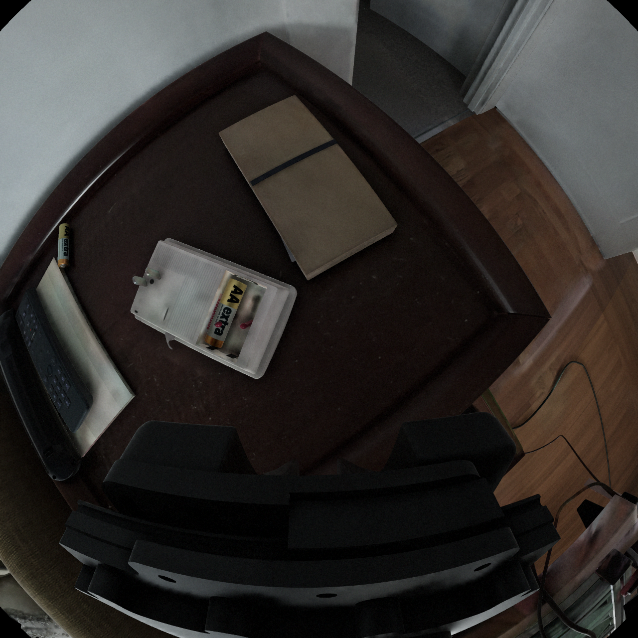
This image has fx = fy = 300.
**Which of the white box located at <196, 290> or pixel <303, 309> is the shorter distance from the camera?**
The white box located at <196, 290>.

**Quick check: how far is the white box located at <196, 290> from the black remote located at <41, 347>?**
21 centimeters.

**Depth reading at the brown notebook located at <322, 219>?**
21 centimeters.

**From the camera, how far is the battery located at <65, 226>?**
23 centimeters.

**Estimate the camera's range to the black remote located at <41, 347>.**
21 centimeters.

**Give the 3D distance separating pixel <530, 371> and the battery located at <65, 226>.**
126 centimeters.

